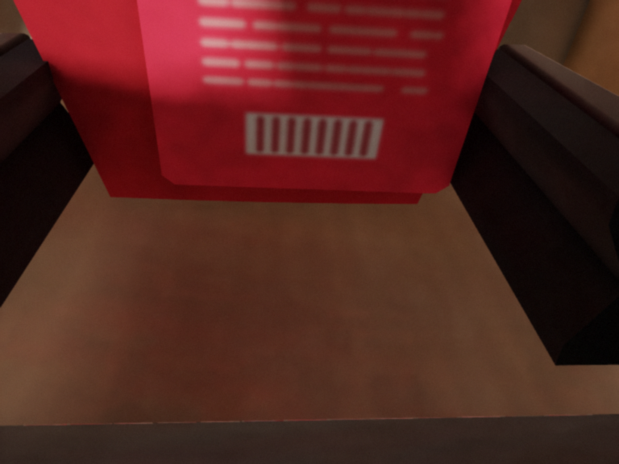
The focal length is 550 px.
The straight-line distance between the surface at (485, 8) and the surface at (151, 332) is 7.6 cm.
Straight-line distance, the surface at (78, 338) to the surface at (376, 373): 5.4 cm.
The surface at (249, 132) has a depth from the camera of 8.9 cm.
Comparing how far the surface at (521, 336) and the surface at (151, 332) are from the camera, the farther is the surface at (521, 336).
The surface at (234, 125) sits 8.7 cm from the camera.
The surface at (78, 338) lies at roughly 9.7 cm from the camera.
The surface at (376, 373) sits 10.5 cm from the camera.
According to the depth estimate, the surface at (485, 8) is 7.5 cm from the camera.
